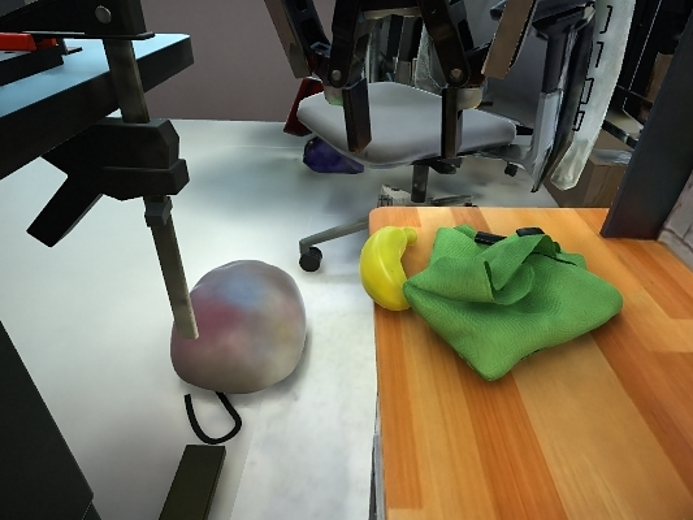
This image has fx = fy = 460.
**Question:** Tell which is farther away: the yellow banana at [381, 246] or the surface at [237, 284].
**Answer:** The more distant is the surface at [237, 284].

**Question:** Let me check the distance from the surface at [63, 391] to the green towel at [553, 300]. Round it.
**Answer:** Just about 104 cm.

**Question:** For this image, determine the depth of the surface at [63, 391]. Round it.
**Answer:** About 97 cm.

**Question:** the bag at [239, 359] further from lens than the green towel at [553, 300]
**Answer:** Yes.

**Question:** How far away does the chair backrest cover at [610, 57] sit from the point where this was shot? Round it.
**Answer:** About 103 cm from the camera.

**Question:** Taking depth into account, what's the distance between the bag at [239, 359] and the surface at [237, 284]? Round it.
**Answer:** 19 cm or so.

